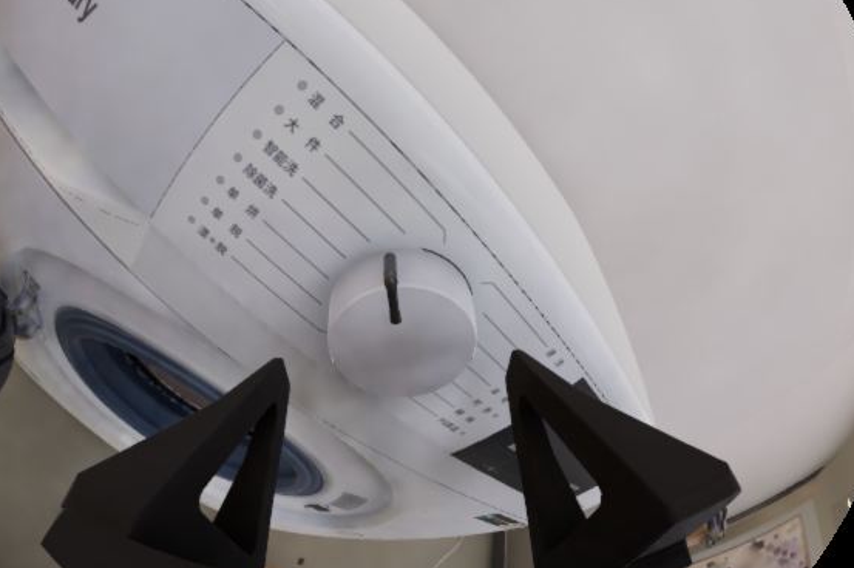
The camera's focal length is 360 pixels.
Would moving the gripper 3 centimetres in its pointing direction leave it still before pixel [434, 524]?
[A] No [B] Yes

B

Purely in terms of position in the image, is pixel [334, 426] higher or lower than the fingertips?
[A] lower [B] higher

A

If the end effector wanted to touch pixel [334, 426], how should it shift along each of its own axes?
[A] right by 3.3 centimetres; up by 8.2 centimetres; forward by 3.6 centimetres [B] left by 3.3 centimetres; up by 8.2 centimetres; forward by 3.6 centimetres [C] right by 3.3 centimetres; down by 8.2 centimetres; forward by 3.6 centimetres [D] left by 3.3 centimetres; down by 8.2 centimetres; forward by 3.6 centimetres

D

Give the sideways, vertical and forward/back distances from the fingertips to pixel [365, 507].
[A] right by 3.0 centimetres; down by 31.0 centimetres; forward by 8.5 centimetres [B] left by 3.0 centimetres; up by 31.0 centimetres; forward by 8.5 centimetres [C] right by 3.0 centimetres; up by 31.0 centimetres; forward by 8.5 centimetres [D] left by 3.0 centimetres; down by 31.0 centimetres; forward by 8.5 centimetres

D

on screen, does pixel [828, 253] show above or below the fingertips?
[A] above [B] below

A

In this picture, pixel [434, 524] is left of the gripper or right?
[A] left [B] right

B

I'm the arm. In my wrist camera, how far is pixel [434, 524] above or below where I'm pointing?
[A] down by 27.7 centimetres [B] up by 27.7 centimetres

A

